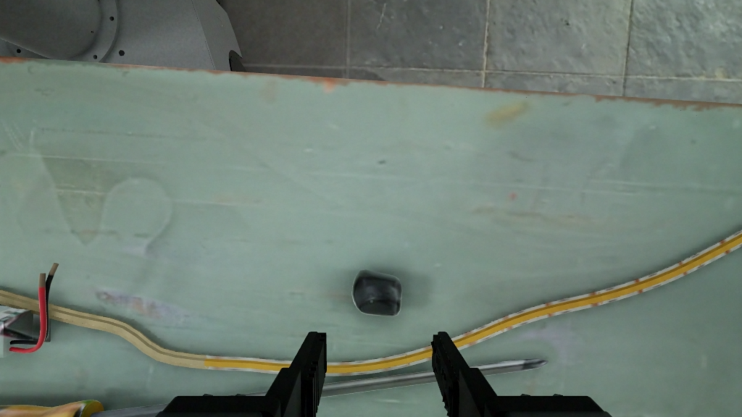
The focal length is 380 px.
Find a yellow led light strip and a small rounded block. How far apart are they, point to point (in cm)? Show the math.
Yellow led light strip: pixel (667, 274), depth ≈ 20.7 cm
Small rounded block: pixel (385, 302), depth ≈ 19.8 cm
Gap in the image plane ≈ 15.6 cm
Depth gap = 20.7 - 19.8 = 0.9 cm
Distance = sqrt(gap in the image plane^2 + depth gap^2) = sqrt(15.6^2 + 0.9^2) = 15.6 cm
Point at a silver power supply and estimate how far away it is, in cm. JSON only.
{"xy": [20, 328], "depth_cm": 20.6}
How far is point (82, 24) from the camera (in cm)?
74.0
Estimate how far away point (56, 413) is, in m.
0.202
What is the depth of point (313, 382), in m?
0.118
